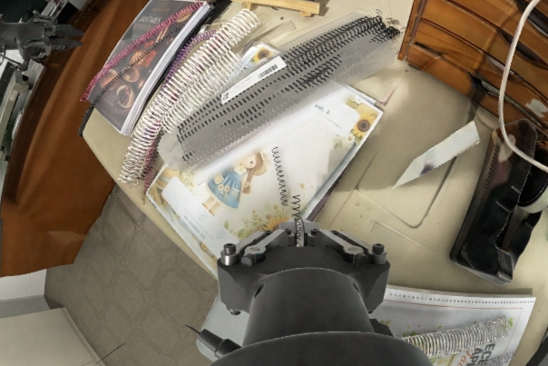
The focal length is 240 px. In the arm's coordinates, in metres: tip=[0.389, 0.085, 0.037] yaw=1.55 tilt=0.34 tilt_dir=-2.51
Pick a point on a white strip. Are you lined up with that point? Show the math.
White strip: pixel (467, 139)
Spot straight below the gripper: (304, 219)
Gap right in the picture ≈ 0.200 m
Gap up in the picture ≈ 0.088 m
Picture right, in the arm's axes = (cos(yaw), sin(yaw)) = (cos(1.55), sin(1.55)) = (0.021, 1.000)
Picture up, in the arm's axes = (-sin(yaw), cos(yaw)) = (-1.000, 0.021)
Move = gap right × picture right + gap up × picture up = 0.200 × (0.021, 1.000) + 0.088 × (-1.000, 0.021) = (-0.084, 0.202) m
New position = tip + move = (0.389, 0.085) + (-0.084, 0.202) = (0.305, 0.287) m
Distance to move = √((-0.084)² + 0.202²) = 0.219 m
Lined up (within 0.02 m)? 0.219 ≥ 0.02, so no
